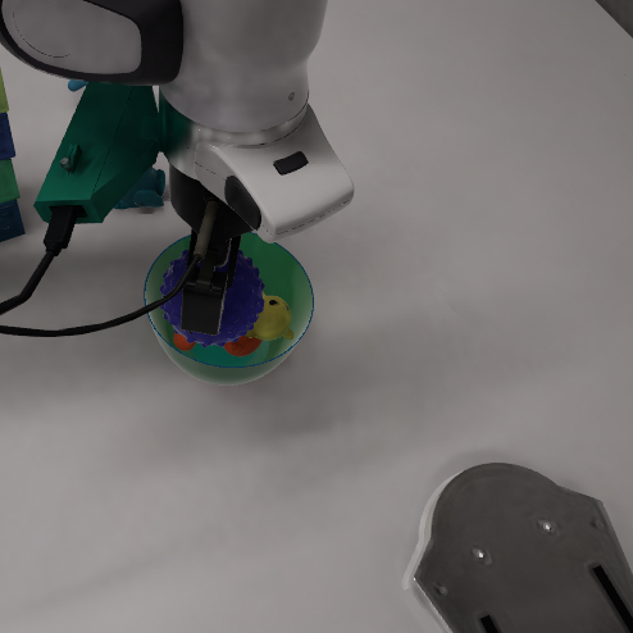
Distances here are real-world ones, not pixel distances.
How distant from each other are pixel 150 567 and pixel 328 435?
0.636 feet

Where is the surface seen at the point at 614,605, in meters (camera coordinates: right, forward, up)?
(0.242, 0.622, -0.235)

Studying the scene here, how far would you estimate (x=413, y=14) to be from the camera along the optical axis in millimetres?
1091

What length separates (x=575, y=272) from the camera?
0.852m

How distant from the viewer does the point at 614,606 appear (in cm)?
62.2

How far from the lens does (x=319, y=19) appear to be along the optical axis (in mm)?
368

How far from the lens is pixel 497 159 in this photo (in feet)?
3.080

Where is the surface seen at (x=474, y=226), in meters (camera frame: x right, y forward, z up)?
(0.185, 0.866, 0.106)

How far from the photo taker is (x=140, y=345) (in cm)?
70.4

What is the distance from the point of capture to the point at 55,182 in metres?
0.419

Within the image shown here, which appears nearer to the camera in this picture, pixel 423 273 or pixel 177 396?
pixel 177 396

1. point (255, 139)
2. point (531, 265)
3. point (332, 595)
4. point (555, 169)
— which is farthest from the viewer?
point (555, 169)

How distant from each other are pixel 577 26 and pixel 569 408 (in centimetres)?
68.8

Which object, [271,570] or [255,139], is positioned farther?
[271,570]

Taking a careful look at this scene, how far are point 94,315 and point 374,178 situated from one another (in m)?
0.373

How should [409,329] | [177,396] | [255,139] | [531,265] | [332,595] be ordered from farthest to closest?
[531,265] > [409,329] > [177,396] > [332,595] > [255,139]

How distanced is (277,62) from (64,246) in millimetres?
155

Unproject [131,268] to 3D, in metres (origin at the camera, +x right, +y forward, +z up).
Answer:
(-0.191, 0.752, 0.050)

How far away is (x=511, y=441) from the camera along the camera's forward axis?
2.347 ft

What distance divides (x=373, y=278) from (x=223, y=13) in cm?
48.2

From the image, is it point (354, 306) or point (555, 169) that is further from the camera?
point (555, 169)

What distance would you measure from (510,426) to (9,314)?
495 millimetres

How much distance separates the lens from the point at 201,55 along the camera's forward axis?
36.0 centimetres
